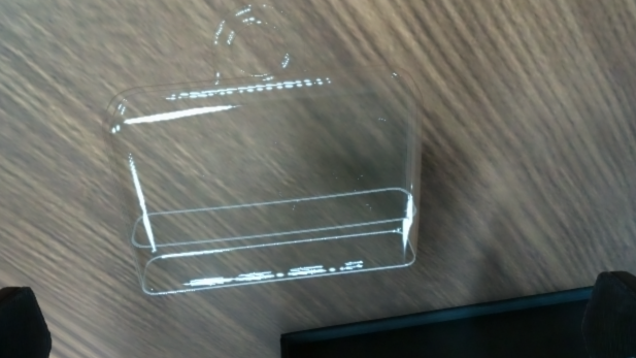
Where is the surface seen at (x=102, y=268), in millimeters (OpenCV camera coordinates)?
(-63, 26, 171)

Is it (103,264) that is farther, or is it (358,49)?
(103,264)

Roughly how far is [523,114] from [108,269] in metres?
0.126

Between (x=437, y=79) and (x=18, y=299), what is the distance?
0.108 meters

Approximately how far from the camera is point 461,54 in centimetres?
14.8

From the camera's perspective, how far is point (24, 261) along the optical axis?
166mm

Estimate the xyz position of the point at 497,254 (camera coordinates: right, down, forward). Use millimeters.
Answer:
(57, 24, 188)

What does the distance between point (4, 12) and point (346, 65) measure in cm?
7.9

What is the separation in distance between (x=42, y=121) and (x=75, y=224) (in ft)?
0.106

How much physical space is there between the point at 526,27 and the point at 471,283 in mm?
86

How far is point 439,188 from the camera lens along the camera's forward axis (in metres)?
0.171

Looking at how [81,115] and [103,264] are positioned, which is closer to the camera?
[81,115]

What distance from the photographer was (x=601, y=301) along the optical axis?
0.094 meters

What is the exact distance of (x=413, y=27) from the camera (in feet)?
0.469

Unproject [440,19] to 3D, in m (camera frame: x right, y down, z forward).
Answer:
(0.030, -0.039, 0.143)

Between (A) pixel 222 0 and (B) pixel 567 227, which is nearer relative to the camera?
(A) pixel 222 0

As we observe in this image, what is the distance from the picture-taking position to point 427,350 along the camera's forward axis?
18.9cm

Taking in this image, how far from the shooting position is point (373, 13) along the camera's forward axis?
140mm

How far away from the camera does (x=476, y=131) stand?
6.36 inches

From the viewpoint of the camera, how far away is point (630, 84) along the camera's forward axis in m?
0.159

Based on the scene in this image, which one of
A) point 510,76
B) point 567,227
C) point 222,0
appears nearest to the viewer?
point 222,0

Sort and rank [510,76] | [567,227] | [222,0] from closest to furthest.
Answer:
[222,0], [510,76], [567,227]
